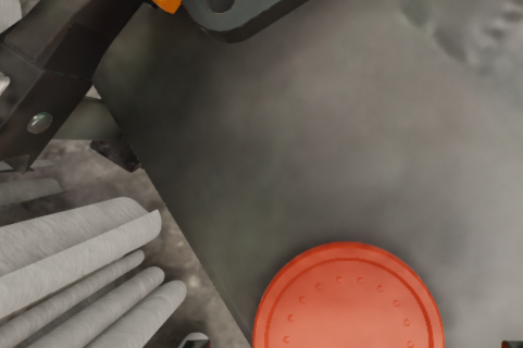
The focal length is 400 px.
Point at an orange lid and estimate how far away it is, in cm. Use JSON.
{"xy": [326, 321], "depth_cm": 14.4}
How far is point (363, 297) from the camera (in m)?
0.144
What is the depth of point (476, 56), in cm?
15.5
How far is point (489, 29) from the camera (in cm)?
15.5
